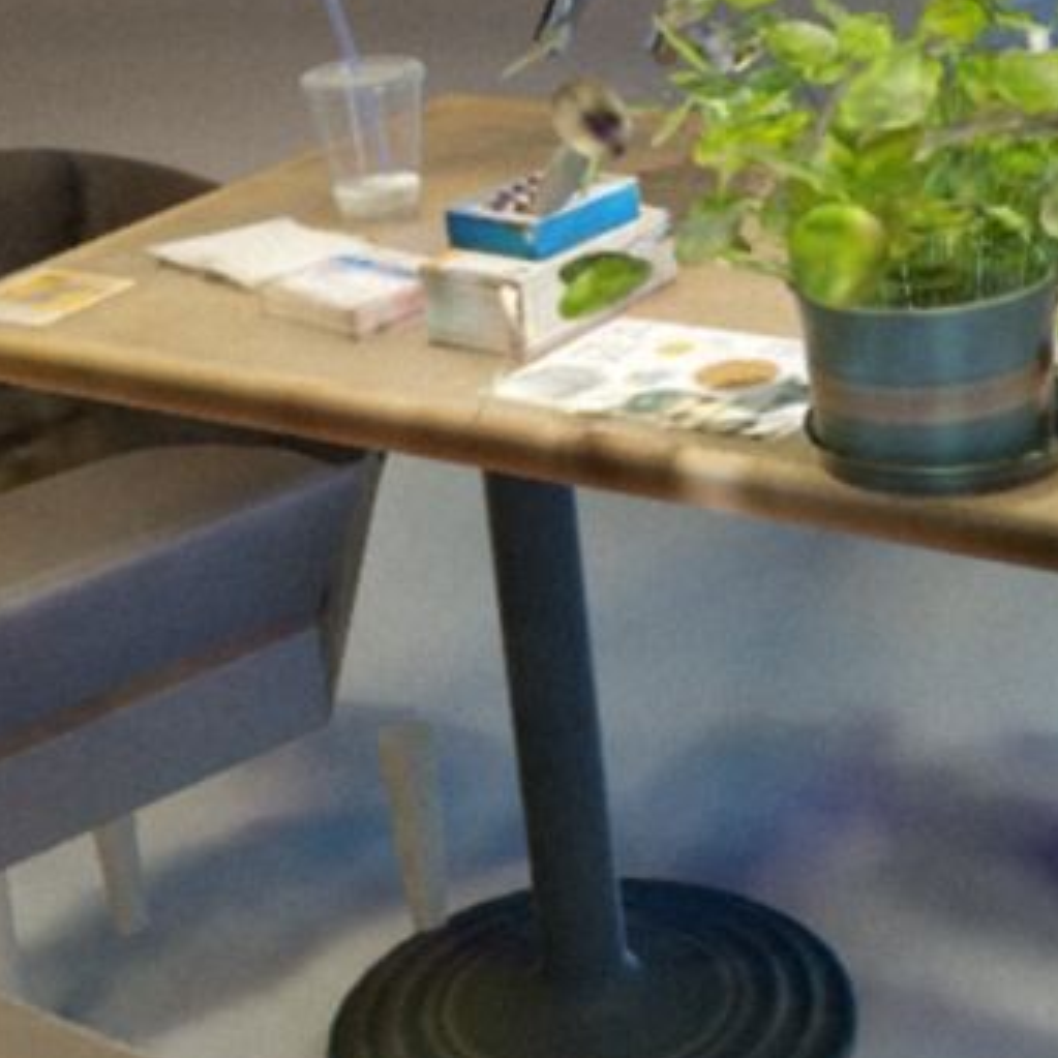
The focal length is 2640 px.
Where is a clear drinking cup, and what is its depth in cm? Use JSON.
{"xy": [373, 125], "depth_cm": 191.5}
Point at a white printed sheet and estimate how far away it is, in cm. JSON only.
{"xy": [705, 361], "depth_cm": 158.8}
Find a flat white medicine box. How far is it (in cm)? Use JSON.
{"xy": [398, 302], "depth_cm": 171.3}
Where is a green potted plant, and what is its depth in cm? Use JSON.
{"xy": [901, 355], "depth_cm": 133.7}
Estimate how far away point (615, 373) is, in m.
1.584
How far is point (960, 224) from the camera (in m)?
1.303
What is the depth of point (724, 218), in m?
1.365
